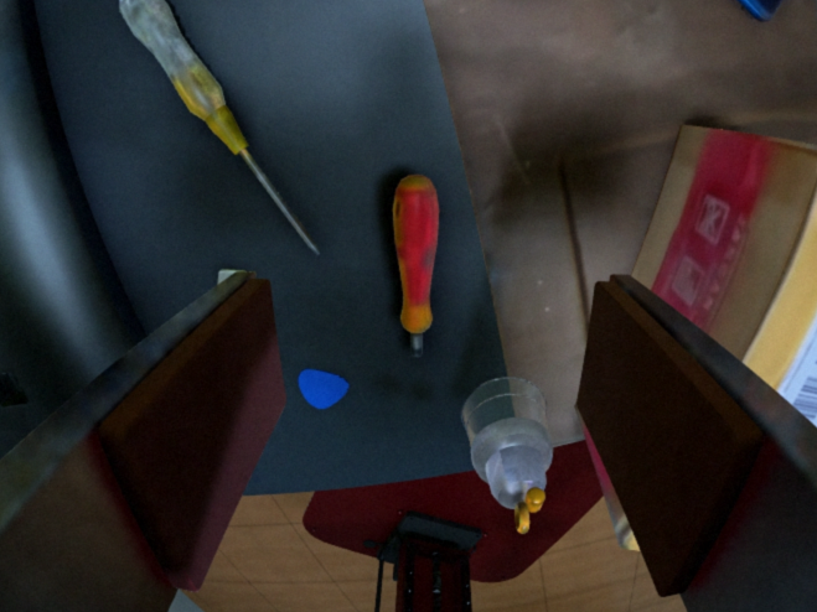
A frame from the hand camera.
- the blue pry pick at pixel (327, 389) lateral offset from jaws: Left: 2.4 inches
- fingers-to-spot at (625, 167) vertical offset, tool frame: Up: 0.8 inches
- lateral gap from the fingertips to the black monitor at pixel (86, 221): Left: 7.7 inches
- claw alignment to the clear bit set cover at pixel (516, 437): Right: 1.7 inches / down: 4.4 inches
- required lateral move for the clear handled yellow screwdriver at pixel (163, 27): Left
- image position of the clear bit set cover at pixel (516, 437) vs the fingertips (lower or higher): Lower
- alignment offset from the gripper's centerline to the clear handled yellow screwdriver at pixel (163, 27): Left: 4.9 inches / up: 3.6 inches
